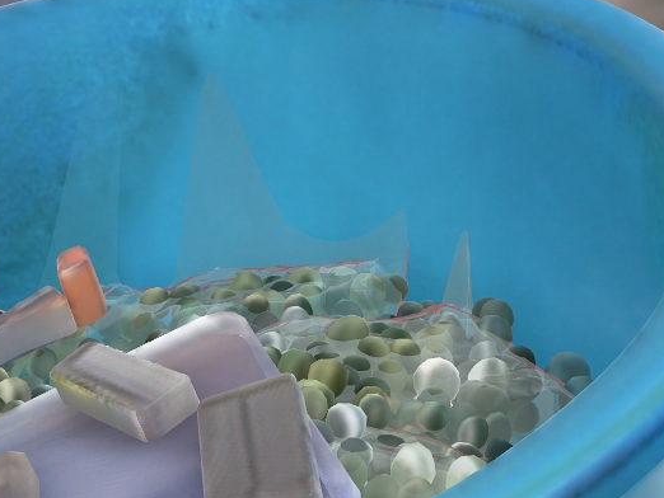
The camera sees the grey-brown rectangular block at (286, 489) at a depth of forty-one centimetres.
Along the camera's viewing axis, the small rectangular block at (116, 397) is forty-four centimetres out.
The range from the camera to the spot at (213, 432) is forty-three centimetres.
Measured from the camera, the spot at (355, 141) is fifty-four centimetres away.
